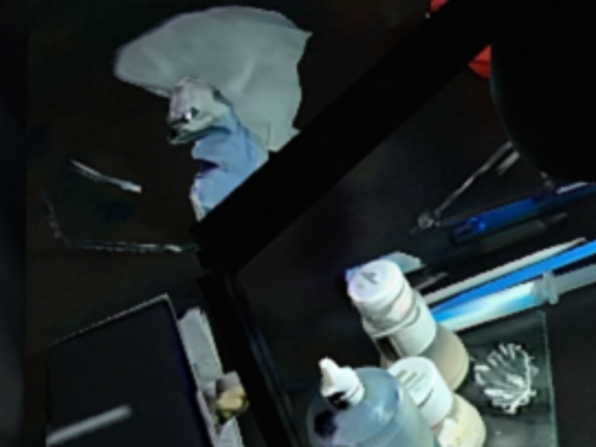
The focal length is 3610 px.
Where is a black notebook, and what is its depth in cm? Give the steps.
Location: (144, 375)
Endpoints: (46, 433), (239, 433)
Apparent size = 239 - 46 = 193 px
Actual size ≈ 12.0 cm
Distance = focal length × actual size / apparent size = 3610 × 12.0 / 193 = 224.5 cm
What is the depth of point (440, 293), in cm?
219.5
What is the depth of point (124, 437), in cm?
216.2
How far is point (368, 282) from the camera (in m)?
2.087
